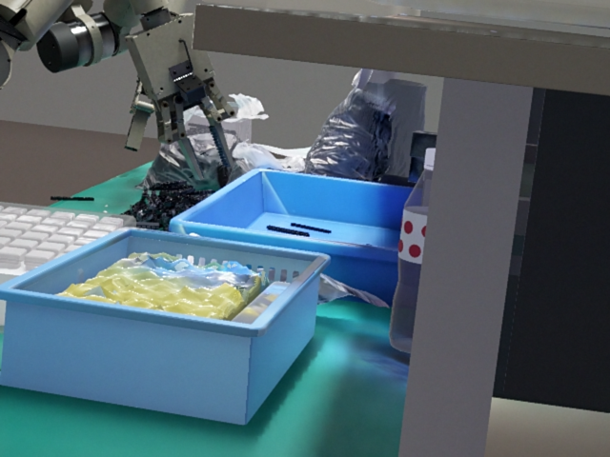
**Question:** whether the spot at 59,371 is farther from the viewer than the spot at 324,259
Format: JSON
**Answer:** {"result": false}

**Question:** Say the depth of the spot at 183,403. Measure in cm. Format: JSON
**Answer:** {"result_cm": 100.3}

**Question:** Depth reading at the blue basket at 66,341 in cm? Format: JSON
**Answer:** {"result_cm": 101.5}

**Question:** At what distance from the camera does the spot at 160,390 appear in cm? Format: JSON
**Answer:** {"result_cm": 100.6}

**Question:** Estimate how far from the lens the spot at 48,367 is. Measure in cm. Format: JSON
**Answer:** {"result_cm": 102.1}

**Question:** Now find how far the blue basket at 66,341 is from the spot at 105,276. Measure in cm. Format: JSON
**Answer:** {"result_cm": 19.0}

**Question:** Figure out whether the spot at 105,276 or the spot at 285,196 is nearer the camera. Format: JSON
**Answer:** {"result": "spot at 105,276"}

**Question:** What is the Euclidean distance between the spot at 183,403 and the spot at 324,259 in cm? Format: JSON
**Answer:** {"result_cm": 31.0}

